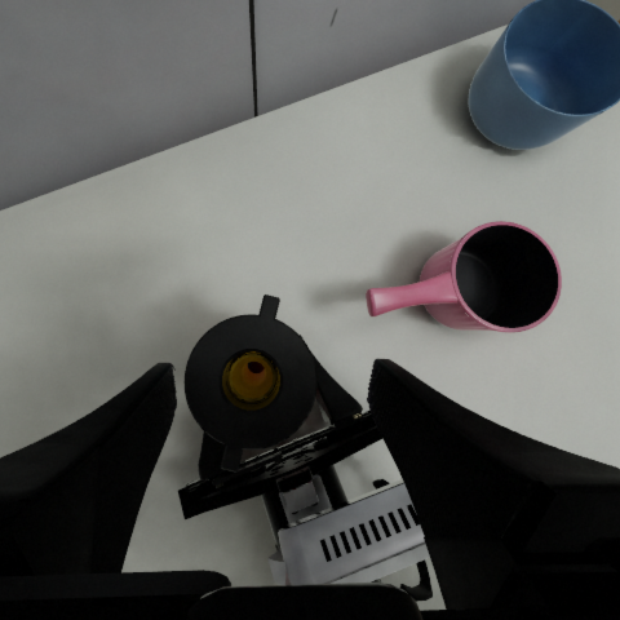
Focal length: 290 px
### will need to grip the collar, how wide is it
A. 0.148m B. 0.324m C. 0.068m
C

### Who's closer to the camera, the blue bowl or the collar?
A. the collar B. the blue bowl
A

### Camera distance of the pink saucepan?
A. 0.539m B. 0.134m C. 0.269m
C

